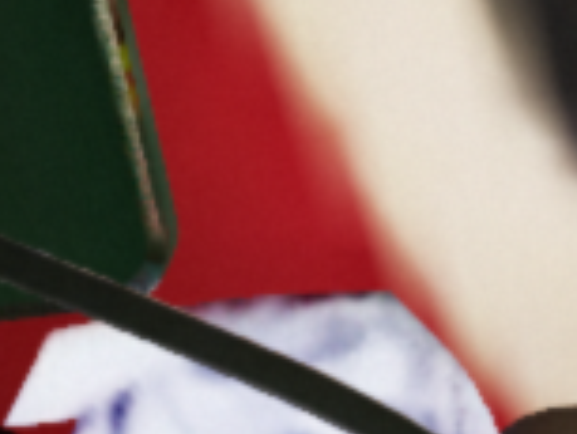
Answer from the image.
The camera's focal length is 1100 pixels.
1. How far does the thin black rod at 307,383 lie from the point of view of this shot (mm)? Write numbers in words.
One hundred thirty-two millimetres.
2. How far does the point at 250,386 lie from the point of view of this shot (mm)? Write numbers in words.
One hundred thirty-five millimetres.
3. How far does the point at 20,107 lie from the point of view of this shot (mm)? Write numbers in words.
One hundred forty-one millimetres.
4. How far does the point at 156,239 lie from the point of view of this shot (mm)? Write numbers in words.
One hundred forty-seven millimetres.
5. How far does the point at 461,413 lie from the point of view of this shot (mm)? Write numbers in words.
One hundred forty-five millimetres.
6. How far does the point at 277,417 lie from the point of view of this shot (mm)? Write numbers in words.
One hundred thirty-three millimetres.
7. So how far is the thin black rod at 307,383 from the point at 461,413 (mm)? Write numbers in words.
Twenty-five millimetres.
